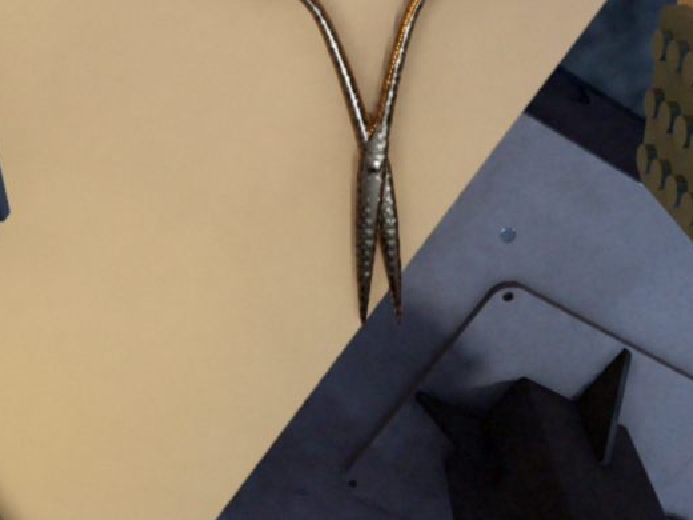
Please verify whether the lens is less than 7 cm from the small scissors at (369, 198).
nope
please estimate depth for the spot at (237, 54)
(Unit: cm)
around 15.4 cm
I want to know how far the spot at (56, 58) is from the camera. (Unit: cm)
around 15.3 cm
